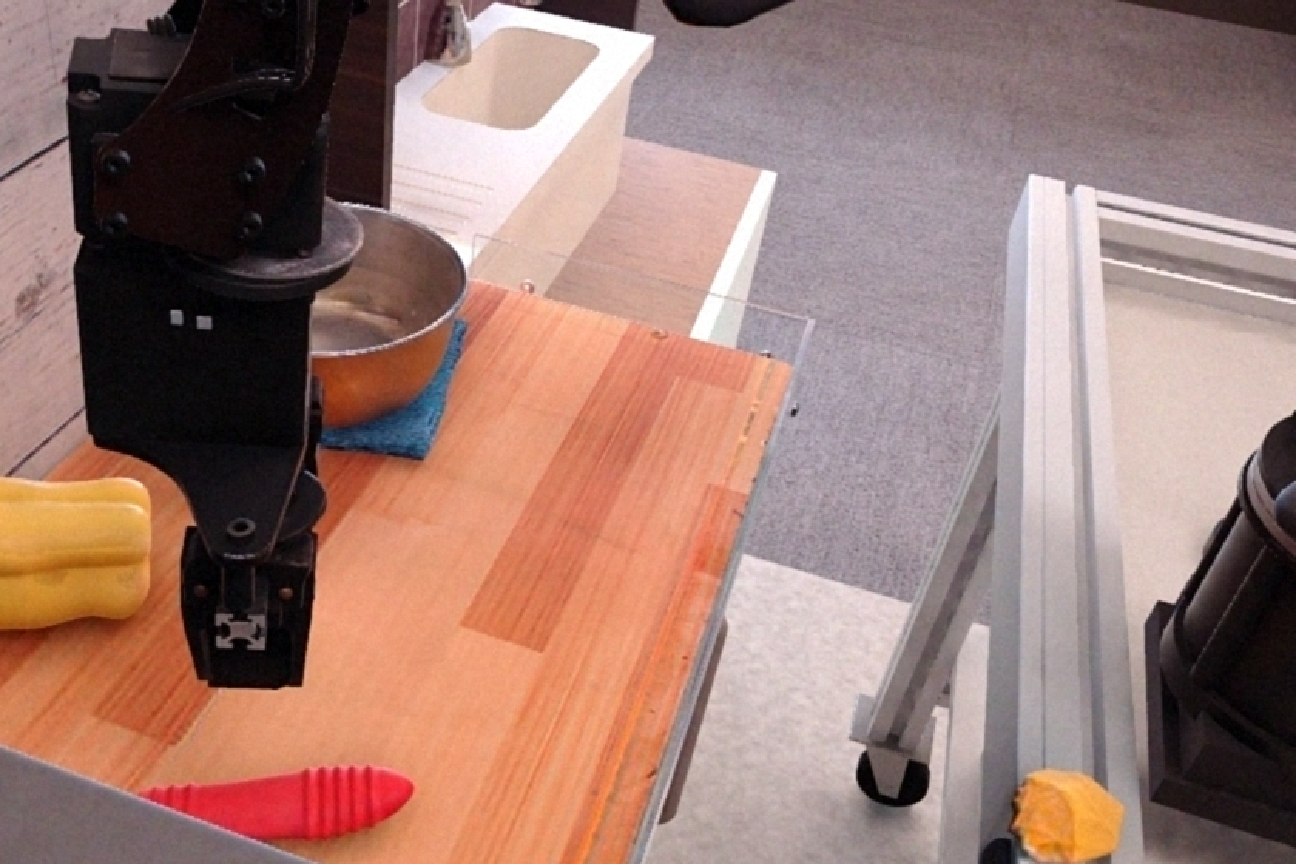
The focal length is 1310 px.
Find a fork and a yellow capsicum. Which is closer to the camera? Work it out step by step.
Fork: pixel (283, 815), depth ≈ 37.3 cm
Yellow capsicum: pixel (91, 548), depth ≈ 41.8 cm
Compare the depths: 37.3 < 41.8
Closer: fork
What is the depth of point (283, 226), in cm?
25.5
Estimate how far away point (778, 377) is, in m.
0.593
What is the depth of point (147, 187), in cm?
24.0
